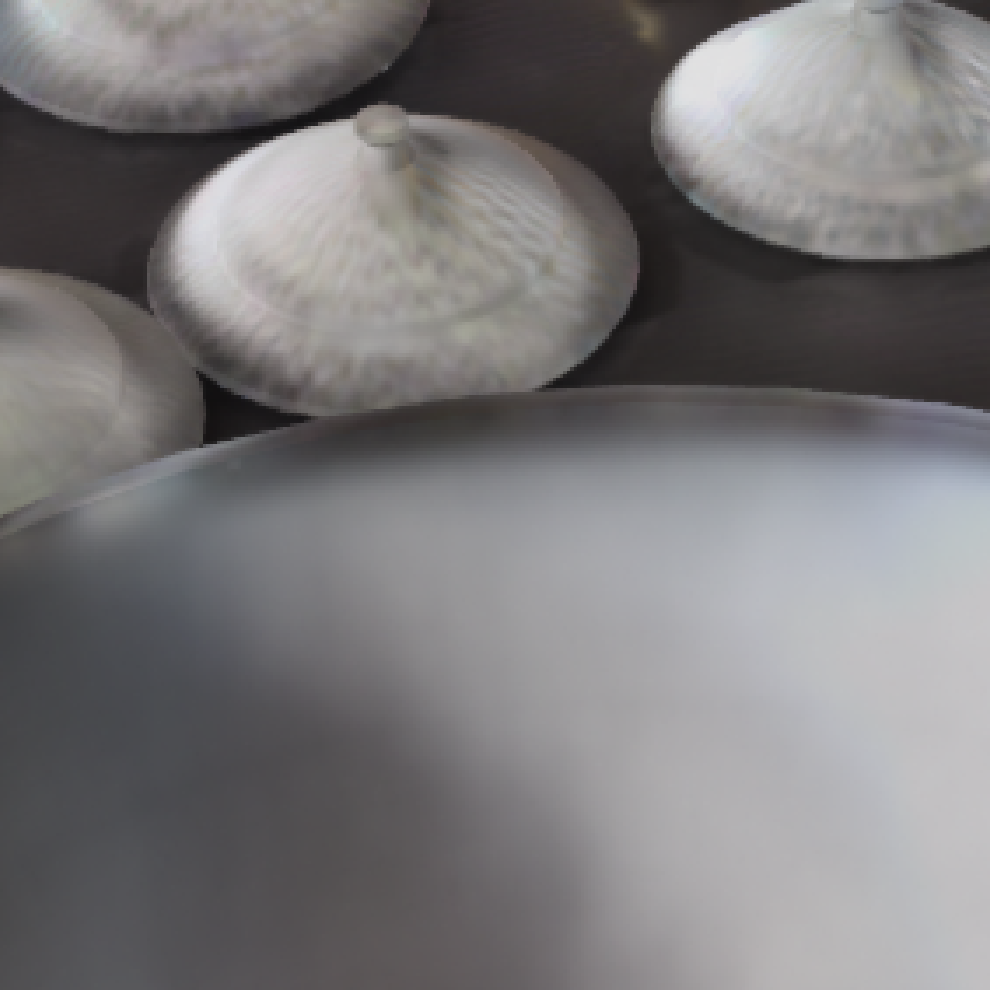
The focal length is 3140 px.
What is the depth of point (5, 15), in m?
0.221
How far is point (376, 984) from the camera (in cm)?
14.5
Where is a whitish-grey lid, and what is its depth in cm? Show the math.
Location: (481, 302)
Opposite edges: (147, 288), (632, 224)
Span in pixels = √((632 − 147)² + (288 − 224)²) = 489 px
Actual span ≈ 3.0 cm
Depth = focal length × actual span / span in pixels = 3140 × 3.0 / 489 = 19.3 cm
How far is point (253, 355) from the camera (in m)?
0.188
